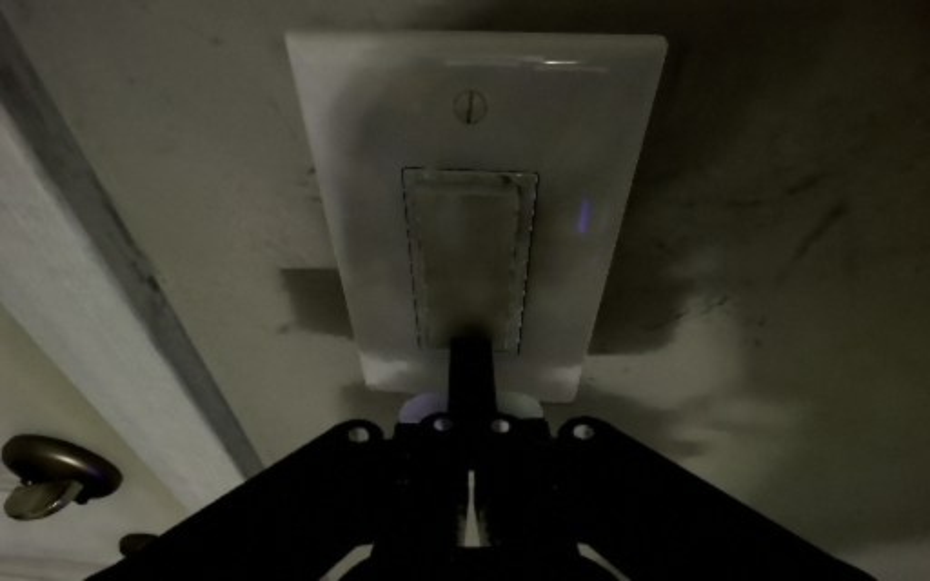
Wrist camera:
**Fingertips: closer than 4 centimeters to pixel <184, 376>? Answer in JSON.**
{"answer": false}

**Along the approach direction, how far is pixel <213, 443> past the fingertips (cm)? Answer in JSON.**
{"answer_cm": 2.6}

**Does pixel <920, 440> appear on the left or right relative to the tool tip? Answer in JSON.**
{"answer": "right"}

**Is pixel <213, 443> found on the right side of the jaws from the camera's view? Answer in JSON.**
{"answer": false}

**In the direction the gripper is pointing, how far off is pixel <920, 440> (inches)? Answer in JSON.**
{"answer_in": 0.4}

